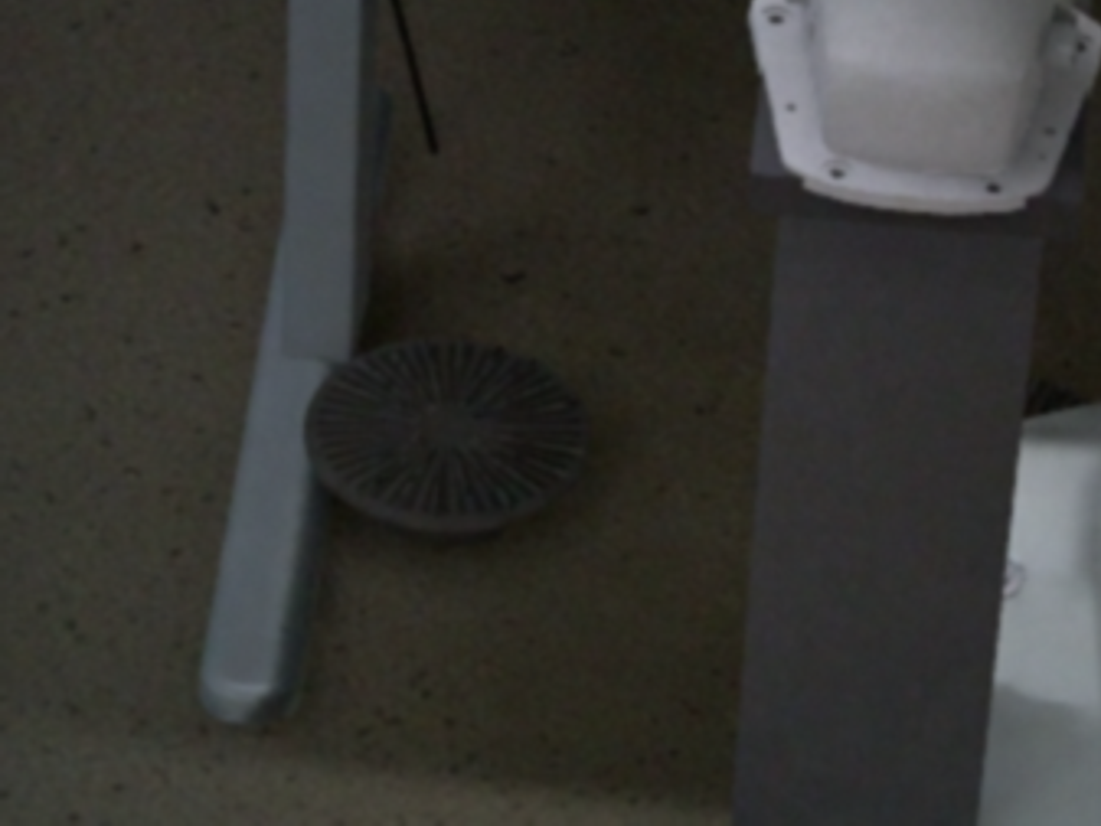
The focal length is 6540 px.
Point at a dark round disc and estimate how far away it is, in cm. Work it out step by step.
Position in the image: (426, 442)
Endpoints: (307, 451), (590, 434)
Span in pixels = sqrt((590 - 307)^2 + (451 - 434)^2) = 284 px
Actual span: about 19.3 cm
Distance = focal length * actual span / span in pixels = 6540 * 19.3 / 284 = 444.4 cm
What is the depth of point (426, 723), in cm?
429.0
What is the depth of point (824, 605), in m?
3.62
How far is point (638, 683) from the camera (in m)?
4.33
